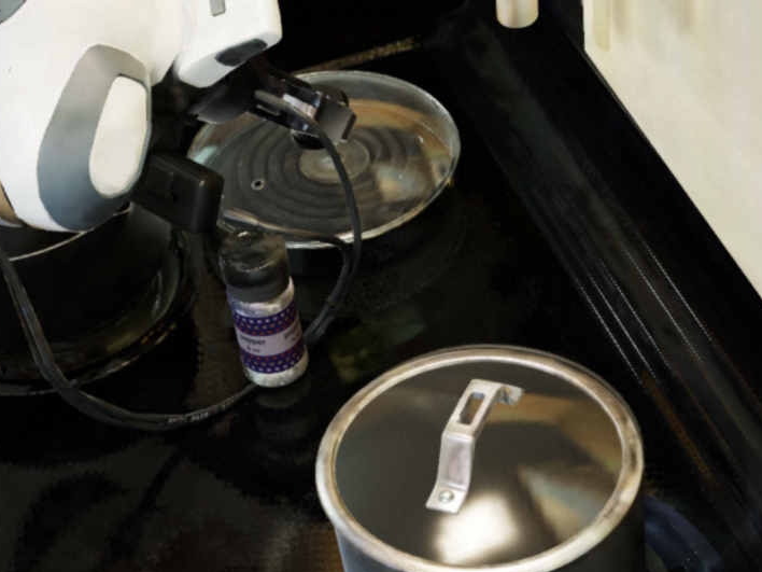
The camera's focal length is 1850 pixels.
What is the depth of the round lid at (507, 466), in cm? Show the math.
Real size: about 17.7 cm
Edge pixels: (315, 466), (642, 466)
Size in the image = 642 - 315 = 327 px
Depth = focal length * real size / size in the image = 1850 * 17.7 / 327 = 100.1 cm
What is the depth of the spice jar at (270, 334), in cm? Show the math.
Real size: about 4.3 cm
Edge pixels: (237, 341), (301, 328)
Size in the image = sqrt((301 - 237)^2 + (341 - 328)^2) = 65 px
Depth = focal length * real size / size in the image = 1850 * 4.3 / 65 = 122.4 cm
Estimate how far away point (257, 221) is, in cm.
116.3
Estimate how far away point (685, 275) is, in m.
1.23
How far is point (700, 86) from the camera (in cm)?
50.8
